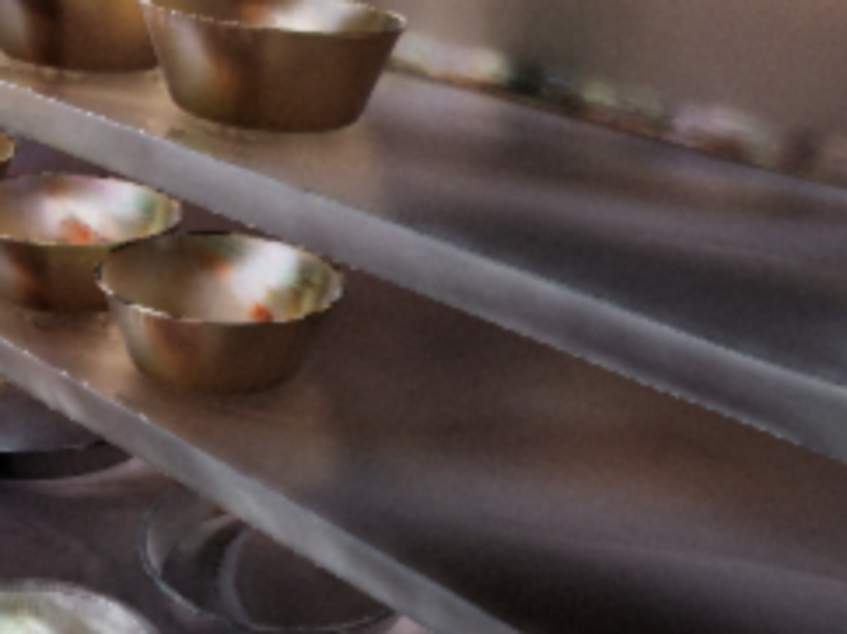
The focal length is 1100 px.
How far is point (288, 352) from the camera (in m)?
0.609
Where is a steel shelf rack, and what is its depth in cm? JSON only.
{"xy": [551, 450], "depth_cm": 61.0}
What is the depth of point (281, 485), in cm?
54.2
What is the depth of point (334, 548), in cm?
51.6
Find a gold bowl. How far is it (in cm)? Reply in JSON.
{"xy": [278, 299], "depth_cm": 69.4}
